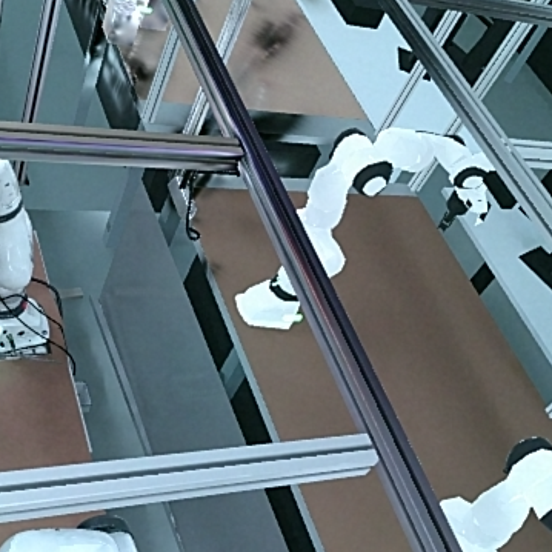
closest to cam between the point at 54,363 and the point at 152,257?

The point at 54,363.

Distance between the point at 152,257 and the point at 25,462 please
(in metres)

1.13 metres.

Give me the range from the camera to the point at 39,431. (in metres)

2.21 metres.

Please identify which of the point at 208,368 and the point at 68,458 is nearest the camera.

The point at 68,458.

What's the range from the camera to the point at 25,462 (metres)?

2.13 metres.

